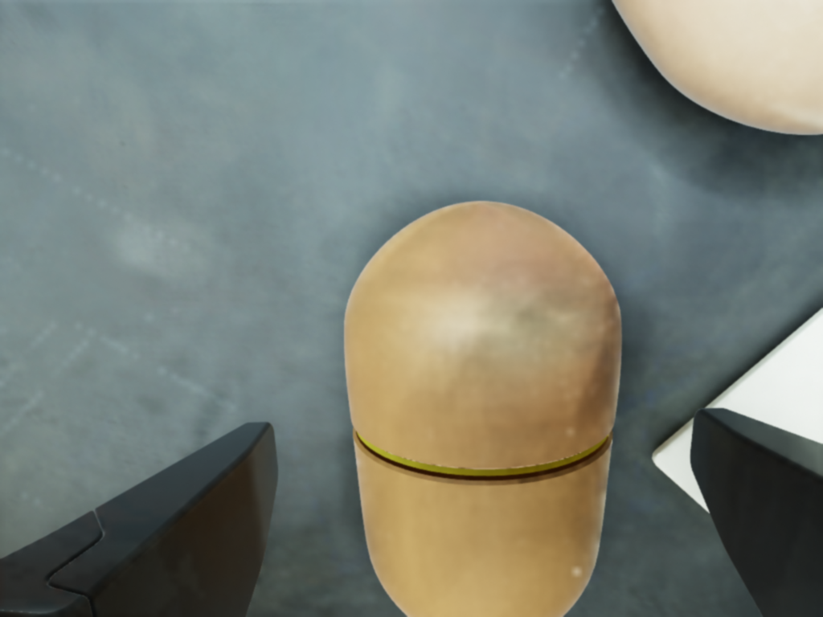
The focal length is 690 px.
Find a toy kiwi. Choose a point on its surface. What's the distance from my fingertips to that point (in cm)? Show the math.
Where the fingertips would meet: pixel (482, 447), depth ≈ 11.0 cm
Toy kiwi: pixel (534, 322), depth ≈ 8.9 cm
Forward = object depth - fingertip depth = 8.9 - 11.0 = -2.1 cm
Right of the fingertips ≈ 0.4 cm
Down from the fingertips ≈ -2.0 cm
Total distance = √(forward² + right² + down²) = √((-2.1)² + 0.4² + (-2.0)²) = 2.9 cm
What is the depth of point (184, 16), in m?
0.12
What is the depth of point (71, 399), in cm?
13.9
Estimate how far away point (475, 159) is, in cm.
12.4
